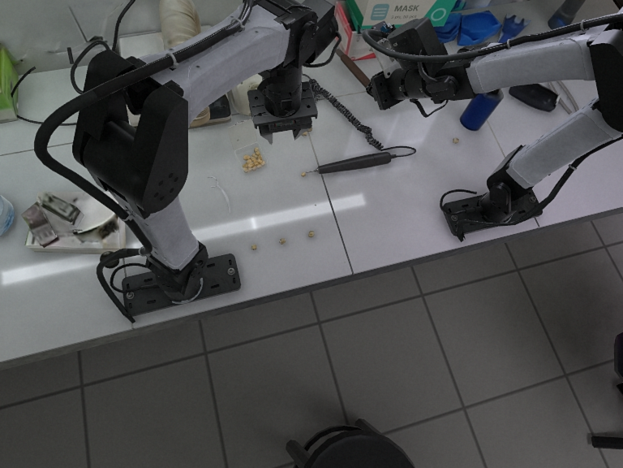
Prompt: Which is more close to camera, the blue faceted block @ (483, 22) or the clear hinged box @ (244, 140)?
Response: the clear hinged box

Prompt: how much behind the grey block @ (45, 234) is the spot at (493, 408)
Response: 72.6 cm

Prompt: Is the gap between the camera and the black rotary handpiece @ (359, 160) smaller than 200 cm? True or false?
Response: true

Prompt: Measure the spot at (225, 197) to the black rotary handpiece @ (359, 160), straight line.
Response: 27.9 cm

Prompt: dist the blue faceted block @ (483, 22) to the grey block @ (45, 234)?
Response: 105.7 cm

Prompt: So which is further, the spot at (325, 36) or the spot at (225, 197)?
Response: the spot at (225, 197)

